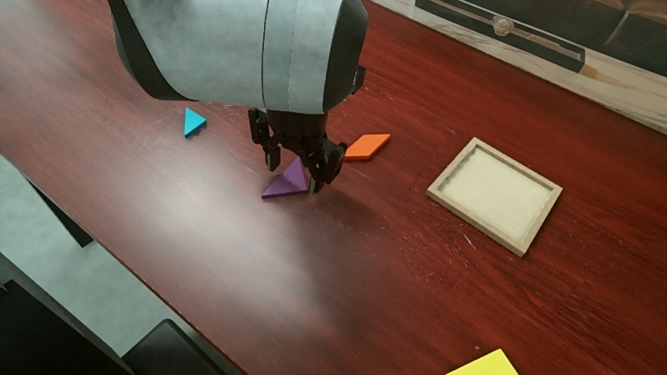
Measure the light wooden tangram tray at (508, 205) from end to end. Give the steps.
Actual size ≈ 15.7 cm
Edges: (451, 163), (541, 223)
Size in pixels = sqrt((541 - 451)^2 + (223 - 163)^2) = 108 px
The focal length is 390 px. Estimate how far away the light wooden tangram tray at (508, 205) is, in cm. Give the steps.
Distance = focal length * actual size / size in pixels = 390 * 15.7 / 108 = 56.7 cm
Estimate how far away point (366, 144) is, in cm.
63.6
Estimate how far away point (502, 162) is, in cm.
65.2
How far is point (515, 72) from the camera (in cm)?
83.3
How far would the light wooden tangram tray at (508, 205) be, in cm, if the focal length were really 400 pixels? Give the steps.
Distance = focal length * actual size / size in pixels = 400 * 15.7 / 108 = 58.1 cm
